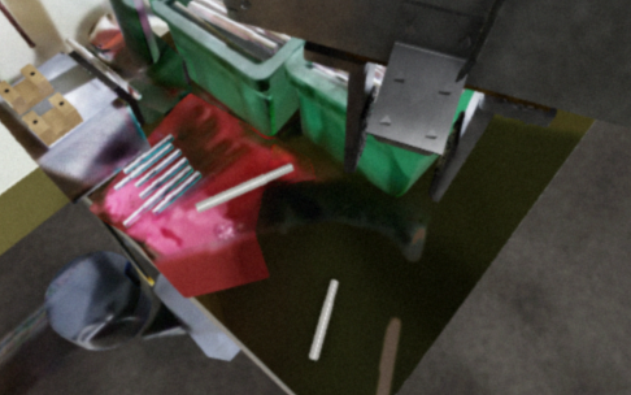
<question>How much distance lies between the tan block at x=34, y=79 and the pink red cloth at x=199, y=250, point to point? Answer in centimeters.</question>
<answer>around 25.4cm</answer>
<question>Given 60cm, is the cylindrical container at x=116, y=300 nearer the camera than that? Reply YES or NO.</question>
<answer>NO</answer>
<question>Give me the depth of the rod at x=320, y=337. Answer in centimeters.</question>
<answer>around 51.5cm</answer>
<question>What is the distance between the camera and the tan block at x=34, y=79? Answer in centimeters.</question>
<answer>around 52.1cm</answer>
